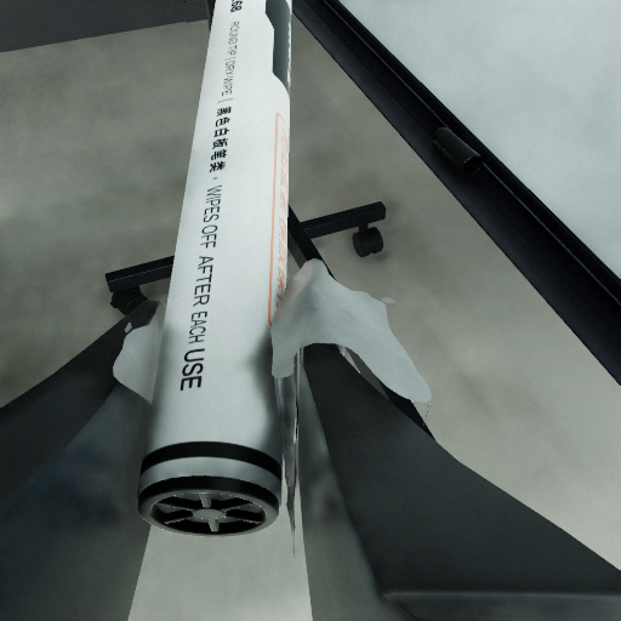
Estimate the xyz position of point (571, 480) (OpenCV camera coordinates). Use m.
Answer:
(0.380, 0.248, 0.982)

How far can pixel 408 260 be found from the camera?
130.8 centimetres

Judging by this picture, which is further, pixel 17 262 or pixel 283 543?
pixel 17 262

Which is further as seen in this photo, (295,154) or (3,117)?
(3,117)

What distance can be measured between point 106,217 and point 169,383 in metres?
1.42

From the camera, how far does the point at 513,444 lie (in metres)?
1.02

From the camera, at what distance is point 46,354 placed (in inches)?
45.82

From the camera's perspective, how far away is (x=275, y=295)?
0.276ft

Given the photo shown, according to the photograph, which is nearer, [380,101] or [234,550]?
[380,101]

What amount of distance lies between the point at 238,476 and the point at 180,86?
1.85 m

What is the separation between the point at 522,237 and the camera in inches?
14.35

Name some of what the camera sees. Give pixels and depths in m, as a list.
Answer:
- marker pen (217, 456): 0.067 m

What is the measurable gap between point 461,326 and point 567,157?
0.88 metres

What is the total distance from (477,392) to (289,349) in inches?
42.02

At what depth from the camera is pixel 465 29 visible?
1.249 feet

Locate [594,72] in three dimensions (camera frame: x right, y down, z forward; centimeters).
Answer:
(12.5, -10.4, 29.6)

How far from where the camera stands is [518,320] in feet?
3.92

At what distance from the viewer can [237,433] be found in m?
0.07
